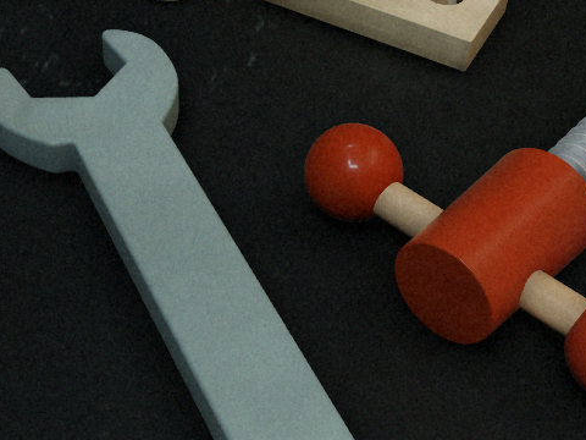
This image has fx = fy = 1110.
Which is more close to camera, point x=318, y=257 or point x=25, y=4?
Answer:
point x=318, y=257
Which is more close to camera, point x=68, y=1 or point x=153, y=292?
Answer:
point x=153, y=292
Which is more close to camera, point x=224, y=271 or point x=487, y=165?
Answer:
point x=224, y=271
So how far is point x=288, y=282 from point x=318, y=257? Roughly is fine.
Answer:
1 centimetre
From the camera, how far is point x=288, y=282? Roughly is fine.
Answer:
23 centimetres
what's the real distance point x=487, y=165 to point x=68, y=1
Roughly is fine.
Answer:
12 centimetres
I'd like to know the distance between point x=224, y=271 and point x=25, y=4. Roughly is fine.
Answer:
11 centimetres
